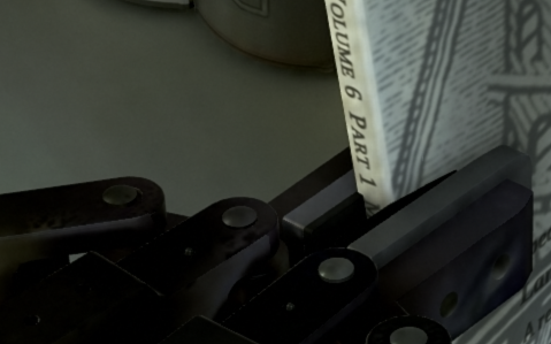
Operator: Estimate how far the spot at (457, 243) lies from the spot at (537, 247) in the physical scene.
Options: 6.4 centimetres | 3.9 centimetres
Robot: 3.9 centimetres
Operator: Measure how far the spot at (416, 2) and the spot at (14, 237) are from each other.
Options: 6.8 centimetres | 14.4 centimetres
Robot: 6.8 centimetres
Operator: I'd like the distance from the camera to the spot at (69, 246).
Options: 38.2 centimetres | 73.9 centimetres
Robot: 38.2 centimetres
Operator: Please tell me the depth of the spot at (457, 243) as seen from the camera.
Options: 37.9 centimetres | 17.3 centimetres | 83.1 centimetres
Robot: 37.9 centimetres
Operator: Depth reading at the spot at (491, 198)?
Options: 82.2 centimetres | 174.2 centimetres | 369.1 centimetres | 38.8 centimetres
Robot: 38.8 centimetres
Operator: Please give distance of the spot at (491, 198) from the spot at (69, 246).
Options: 6.3 centimetres | 4.2 centimetres
Robot: 6.3 centimetres
Operator: Distance of the spot at (537, 247) from the lens?
Options: 65.8 centimetres | 41.5 centimetres
Robot: 41.5 centimetres
Operator: distance from camera to the spot at (14, 285)?
Options: 38.4 centimetres | 17.5 centimetres | 25.9 centimetres
Robot: 38.4 centimetres
